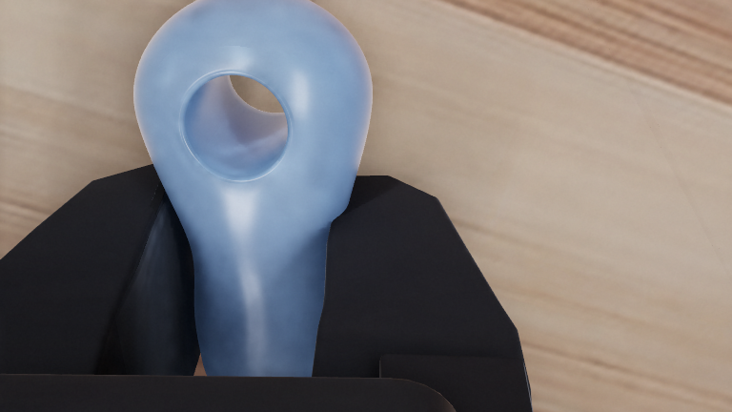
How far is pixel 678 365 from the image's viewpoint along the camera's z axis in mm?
142

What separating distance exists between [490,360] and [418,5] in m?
0.063

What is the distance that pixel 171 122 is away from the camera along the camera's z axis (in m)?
0.076

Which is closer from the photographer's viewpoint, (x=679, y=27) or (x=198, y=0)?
(x=198, y=0)

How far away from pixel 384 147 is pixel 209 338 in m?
0.044

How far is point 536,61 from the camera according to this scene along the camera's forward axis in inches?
4.56

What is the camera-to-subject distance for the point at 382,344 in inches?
2.52

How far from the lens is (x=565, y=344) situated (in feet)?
0.456

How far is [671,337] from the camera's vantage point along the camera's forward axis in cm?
13.9

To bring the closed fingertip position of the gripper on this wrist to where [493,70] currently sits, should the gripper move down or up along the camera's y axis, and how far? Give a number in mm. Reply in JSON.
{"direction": "up", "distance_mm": 24}

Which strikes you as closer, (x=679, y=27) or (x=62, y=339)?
(x=62, y=339)

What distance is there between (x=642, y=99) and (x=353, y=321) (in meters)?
0.070

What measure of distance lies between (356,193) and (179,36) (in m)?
0.025

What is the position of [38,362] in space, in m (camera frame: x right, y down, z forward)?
(-0.023, 0.011, 0.060)

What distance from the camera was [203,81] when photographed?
74mm

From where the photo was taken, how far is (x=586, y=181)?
0.410 feet

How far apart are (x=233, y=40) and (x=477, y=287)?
0.030m

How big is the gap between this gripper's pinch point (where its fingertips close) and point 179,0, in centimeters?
3.6

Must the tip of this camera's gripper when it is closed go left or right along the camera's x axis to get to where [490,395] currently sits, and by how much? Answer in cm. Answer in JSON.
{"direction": "right", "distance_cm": 1.9}

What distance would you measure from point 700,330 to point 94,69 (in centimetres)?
10.2

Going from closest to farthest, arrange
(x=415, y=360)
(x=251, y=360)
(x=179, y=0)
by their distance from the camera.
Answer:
(x=415, y=360) < (x=251, y=360) < (x=179, y=0)

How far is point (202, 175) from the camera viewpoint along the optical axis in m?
0.078

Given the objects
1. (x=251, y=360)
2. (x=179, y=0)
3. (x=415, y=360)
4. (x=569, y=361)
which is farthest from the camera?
(x=569, y=361)

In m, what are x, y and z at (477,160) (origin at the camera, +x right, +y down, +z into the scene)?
(0.016, -0.007, 0.123)

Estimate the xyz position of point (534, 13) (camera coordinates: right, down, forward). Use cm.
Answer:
(2.2, -2.6, 11.3)

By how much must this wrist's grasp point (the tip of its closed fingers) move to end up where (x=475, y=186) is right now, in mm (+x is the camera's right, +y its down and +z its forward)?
(27, -8, 24)

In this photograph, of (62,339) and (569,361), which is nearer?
(62,339)
